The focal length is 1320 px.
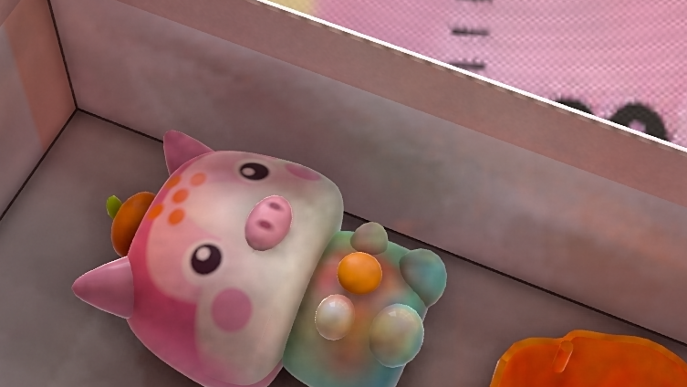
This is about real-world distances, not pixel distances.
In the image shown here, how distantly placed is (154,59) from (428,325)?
0.085 meters

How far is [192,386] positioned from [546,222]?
0.274 ft

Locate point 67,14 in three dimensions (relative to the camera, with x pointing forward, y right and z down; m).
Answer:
(0.293, -0.062, -0.040)

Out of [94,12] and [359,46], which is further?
[94,12]

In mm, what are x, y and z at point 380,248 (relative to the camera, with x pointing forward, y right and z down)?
(266, 8, 11)

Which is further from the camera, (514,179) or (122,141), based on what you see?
(122,141)

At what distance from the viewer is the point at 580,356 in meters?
0.269

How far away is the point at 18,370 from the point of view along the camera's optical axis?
287 mm

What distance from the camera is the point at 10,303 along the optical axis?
296 millimetres

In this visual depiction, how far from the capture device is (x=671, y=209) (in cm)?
25.6

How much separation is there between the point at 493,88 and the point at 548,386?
6.6 centimetres

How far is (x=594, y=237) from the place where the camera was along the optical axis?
275 millimetres

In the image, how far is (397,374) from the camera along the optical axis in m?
0.263

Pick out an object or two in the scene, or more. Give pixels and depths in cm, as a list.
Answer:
- pig toy (286,289): 25.5 cm

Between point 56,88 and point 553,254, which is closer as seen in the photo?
point 553,254

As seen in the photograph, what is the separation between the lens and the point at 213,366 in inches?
10.19

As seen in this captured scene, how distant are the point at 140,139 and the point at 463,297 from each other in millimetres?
87

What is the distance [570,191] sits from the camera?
0.870 feet
